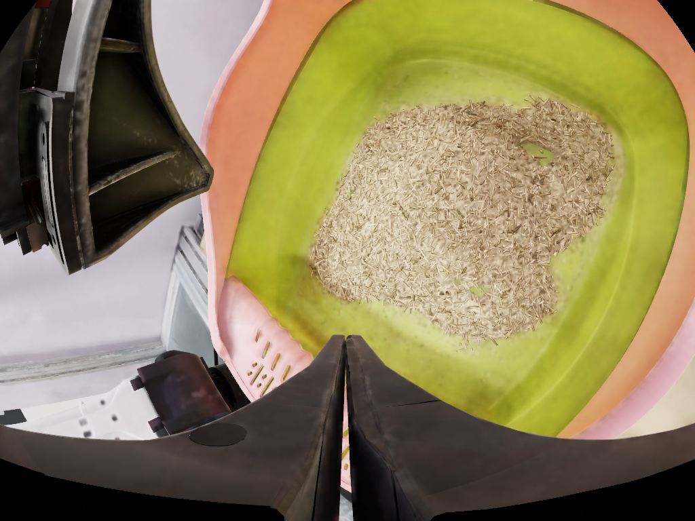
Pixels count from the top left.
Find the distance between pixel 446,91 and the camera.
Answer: 7.8 inches
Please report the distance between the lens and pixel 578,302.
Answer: 5.8 inches
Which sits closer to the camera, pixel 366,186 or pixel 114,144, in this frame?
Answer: pixel 114,144
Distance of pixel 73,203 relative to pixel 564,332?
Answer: 10.1 inches
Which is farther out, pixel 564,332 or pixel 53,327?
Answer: pixel 53,327
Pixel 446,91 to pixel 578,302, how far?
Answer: 7.8 inches
